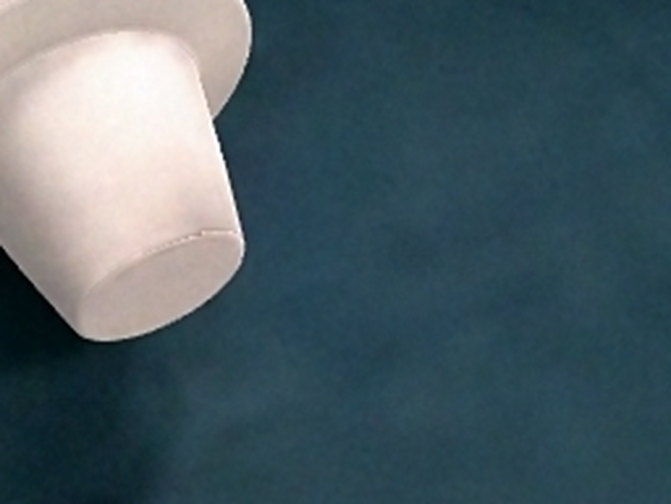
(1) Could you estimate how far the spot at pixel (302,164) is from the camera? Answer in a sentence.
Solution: I'd say 15.4 cm.
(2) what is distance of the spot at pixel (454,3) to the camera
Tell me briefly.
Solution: 17.4 cm or so.
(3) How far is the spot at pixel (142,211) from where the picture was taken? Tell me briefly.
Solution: Looks like 10.8 cm.
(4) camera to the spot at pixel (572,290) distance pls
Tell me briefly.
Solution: Depth: 15.3 cm.
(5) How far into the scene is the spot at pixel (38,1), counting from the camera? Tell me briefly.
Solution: Depth: 10.5 cm.
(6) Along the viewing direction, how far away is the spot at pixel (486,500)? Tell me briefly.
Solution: Maybe 13.7 cm.
